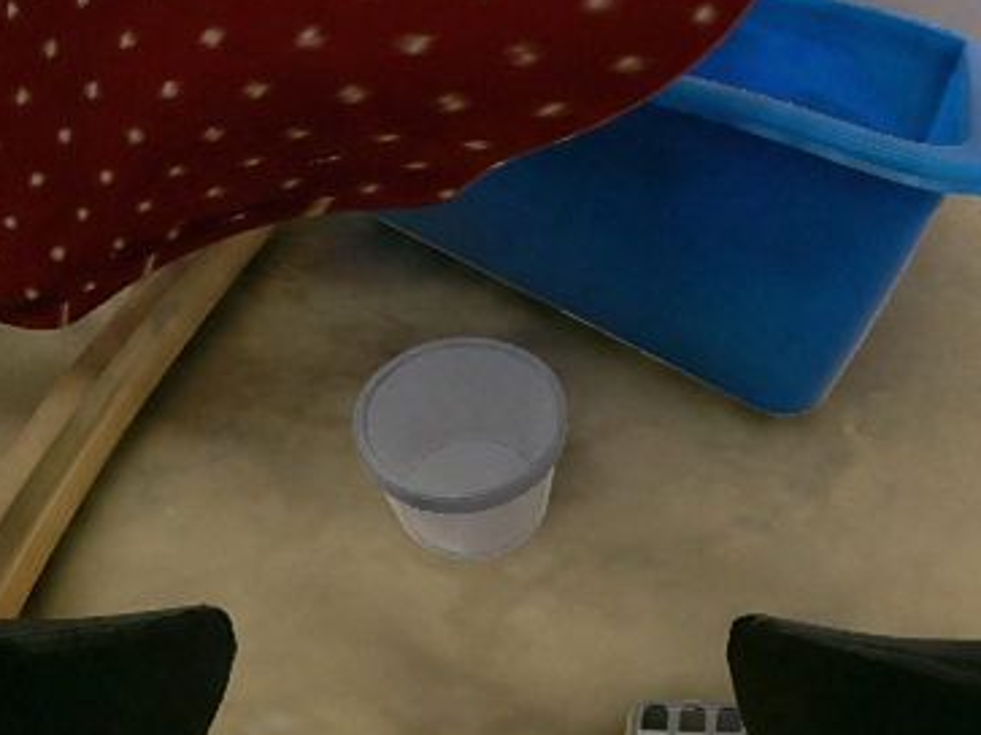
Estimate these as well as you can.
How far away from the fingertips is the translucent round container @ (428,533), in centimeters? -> Estimated at 8.3 centimeters.
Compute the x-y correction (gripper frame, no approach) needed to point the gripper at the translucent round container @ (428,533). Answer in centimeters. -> Move 1.9 centimeters to the left and 4.5 centimeters down.
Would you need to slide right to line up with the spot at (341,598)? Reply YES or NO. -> NO
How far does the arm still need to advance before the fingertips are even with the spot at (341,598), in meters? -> About 0.059 meters, forward only.
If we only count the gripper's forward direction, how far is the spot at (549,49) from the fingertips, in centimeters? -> About 2.8 centimeters along the axis.
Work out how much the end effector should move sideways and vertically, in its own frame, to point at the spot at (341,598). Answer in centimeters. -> Aligning the claw with the spot at (341,598) in gripper coordinates takes 4.8 centimeters to the left and 6.9 centimeters down.
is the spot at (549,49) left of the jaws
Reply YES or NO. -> NO
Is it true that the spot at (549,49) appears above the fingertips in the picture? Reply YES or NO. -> YES.
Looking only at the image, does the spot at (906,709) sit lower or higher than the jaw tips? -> In the image, the spot at (906,709) appears lower than the jaw tips.
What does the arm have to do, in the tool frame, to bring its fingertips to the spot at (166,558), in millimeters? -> The TCP reaches the spot at (166,558) after a tool-frame translation of 119 millimeters to the left, 70 millimeters down and 66 millimeters forward.
